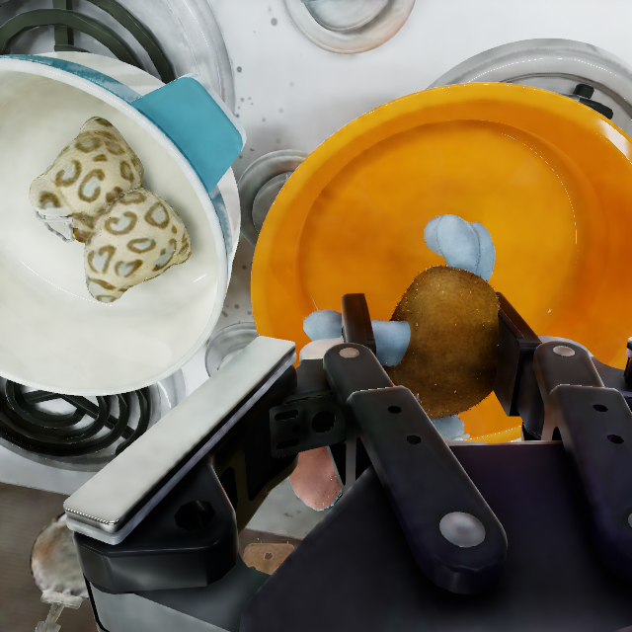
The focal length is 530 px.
**what depth is the surface at (284, 364) at
Roughly is fine. Reply in plain English.**
12 cm or so.

**From this vantage point, how far off is the surface at (206, 207)? Roughly is fine. Reply in plain English.**
Somewhere near 17 cm.

**Measure the surface at (5, 168) to the surface at (395, 40), straight line. Roughly is fine. Reply in plain English.**
Just about 17 cm.

**From the camera, how far is the surface at (5, 168)? Roughly is fine. Reply in plain English.**
About 23 cm from the camera.

**Quick check: how far is the surface at (206, 207) from the surface at (225, 389)? Roughly is fine. Reply in plain English.**
Roughly 9 cm in a straight line.

**how far is the surface at (284, 364) from the surface at (430, 623) in real life
Roughly is fine. Reply in plain English.**
I get 6 cm.

**Quick one: depth of the surface at (395, 40)? Roughly is fine. Reply in plain English.**
Roughly 22 cm from the viewpoint.

